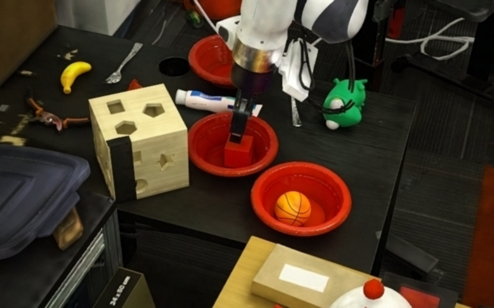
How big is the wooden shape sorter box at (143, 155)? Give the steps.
True size ≈ 19.5 cm
Endpoints: (130, 90), (152, 194)
Size in the image = √((152 - 130)² + (194 - 90)²) = 106 px
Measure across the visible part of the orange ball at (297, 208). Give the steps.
True size ≈ 6.1 cm
Endpoints: (275, 208), (310, 208)
Size in the image = 310 - 275 = 35 px
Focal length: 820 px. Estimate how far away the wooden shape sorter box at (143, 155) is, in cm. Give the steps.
Distance from the camera = focal length · true size / size in the image = 820 · 19.5 / 106 = 150.8 cm
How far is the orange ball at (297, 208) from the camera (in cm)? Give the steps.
Distance from the camera = focal length · true size / size in the image = 820 · 6.1 / 35 = 142.9 cm
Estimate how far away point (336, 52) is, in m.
3.110
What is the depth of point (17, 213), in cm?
123.1
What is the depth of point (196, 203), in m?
1.481
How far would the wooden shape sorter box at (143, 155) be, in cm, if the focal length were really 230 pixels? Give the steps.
Distance from the camera = focal length · true size / size in the image = 230 · 19.5 / 106 = 42.3 cm
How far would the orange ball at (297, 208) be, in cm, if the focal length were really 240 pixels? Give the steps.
Distance from the camera = focal length · true size / size in the image = 240 · 6.1 / 35 = 41.8 cm
